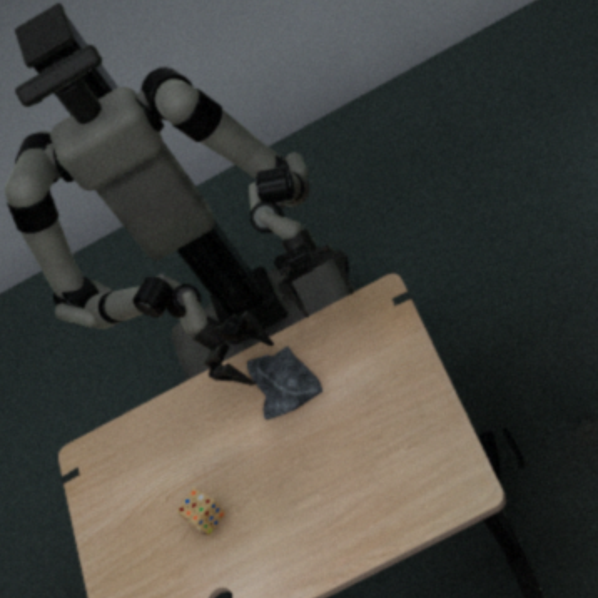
In camera coordinates, the grey cloth near (x=283, y=391) has a depth of 2.74 meters.
Between the surface at (x=151, y=542) and the surface at (x=326, y=62), the lens is nearest to the surface at (x=151, y=542).
Of the wooden puzzle cube near (x=196, y=516) and the surface at (x=537, y=124), the one sitting further away is the surface at (x=537, y=124).
From where the picture was taken, the surface at (x=471, y=224) is about 3.74 meters away.
The range from the camera to the surface at (x=271, y=121) is 4.30 meters.
From the lens, the surface at (x=4, y=259) is about 4.43 meters away.
The surface at (x=366, y=7) sits 4.43 meters from the camera.
